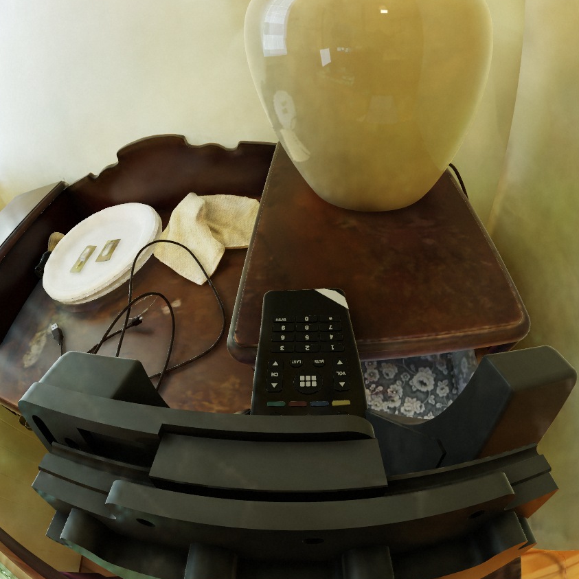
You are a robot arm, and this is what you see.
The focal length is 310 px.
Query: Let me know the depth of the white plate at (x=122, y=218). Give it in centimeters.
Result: Estimated at 57.2cm.
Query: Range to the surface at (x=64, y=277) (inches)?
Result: Depth: 18.7in.
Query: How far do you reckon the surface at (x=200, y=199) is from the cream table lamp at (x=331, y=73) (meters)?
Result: Looks like 0.387m.
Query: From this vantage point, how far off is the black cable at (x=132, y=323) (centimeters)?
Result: Maybe 39.4cm.
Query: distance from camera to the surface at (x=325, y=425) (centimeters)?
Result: Approximately 3.9cm.
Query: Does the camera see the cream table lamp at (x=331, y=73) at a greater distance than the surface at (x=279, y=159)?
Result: no
